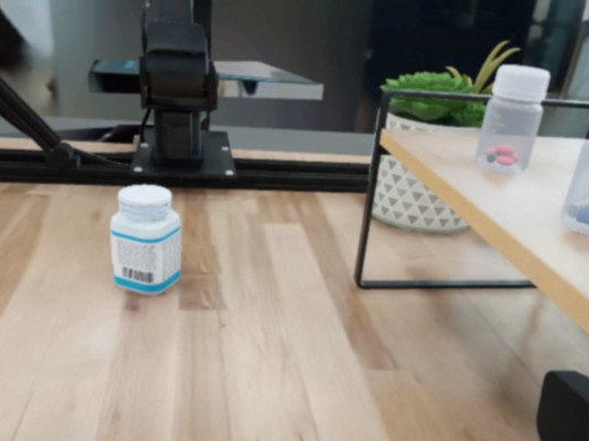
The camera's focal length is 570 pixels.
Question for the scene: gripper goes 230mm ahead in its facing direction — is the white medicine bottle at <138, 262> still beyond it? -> yes
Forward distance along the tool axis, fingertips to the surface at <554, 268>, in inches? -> Roughly 6.1in ahead of the tips.
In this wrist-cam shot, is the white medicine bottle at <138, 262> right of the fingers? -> no
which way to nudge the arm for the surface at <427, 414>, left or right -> right
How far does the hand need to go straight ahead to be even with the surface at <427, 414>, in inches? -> 9.5in ahead.
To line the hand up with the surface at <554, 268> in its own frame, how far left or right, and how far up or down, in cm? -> The gripper should go 11.4cm right and 4.2cm down.
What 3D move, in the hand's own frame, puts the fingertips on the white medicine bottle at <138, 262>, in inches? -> Go 4.9in left, 4.7in down and 14.1in forward.
